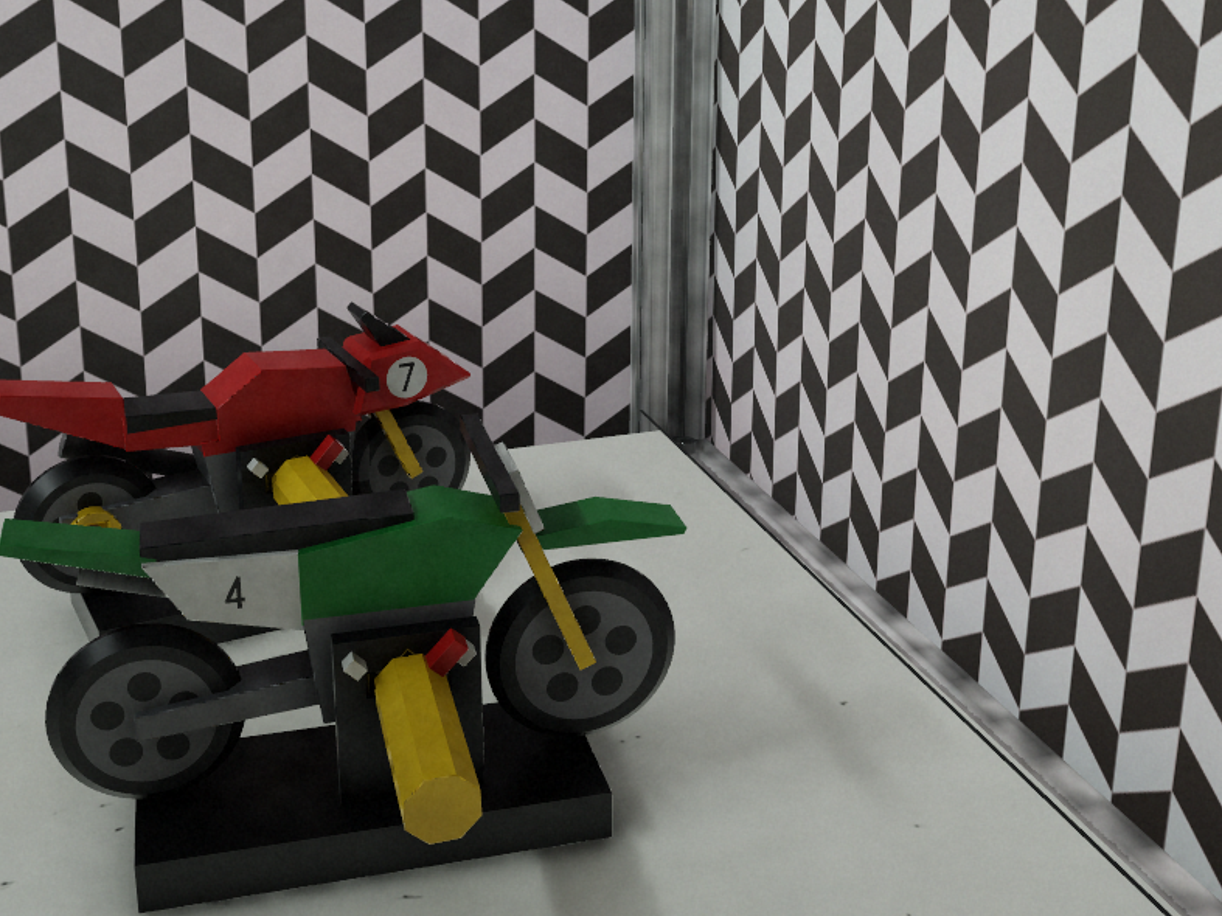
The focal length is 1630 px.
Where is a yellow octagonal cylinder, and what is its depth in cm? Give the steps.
Location: (420, 730)
Opposite edges: (385, 741), (464, 734)
Apparent size = √((464 − 385)² + (741 − 734)²) = 79 px
Physical size ≈ 1.9 cm
Distance = focal length × physical size ÷ apparent size = 1630 × 1.9 ÷ 79 = 39.2 cm
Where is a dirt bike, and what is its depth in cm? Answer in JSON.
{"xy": [163, 694], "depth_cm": 41.9}
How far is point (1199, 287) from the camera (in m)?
0.433
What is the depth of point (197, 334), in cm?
71.6
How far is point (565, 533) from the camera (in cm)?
43.3
